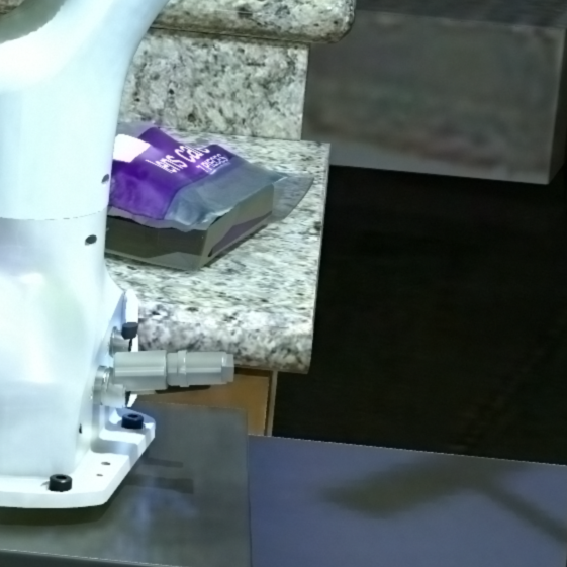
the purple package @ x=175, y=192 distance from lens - 2.83 m.
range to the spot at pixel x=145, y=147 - 2.89 m.
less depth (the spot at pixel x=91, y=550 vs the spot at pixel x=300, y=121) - The spot at pixel x=91, y=550.
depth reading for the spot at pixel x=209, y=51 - 3.18 m.
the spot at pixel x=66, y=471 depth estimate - 2.38 m.
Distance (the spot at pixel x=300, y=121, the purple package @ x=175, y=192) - 0.38 m.
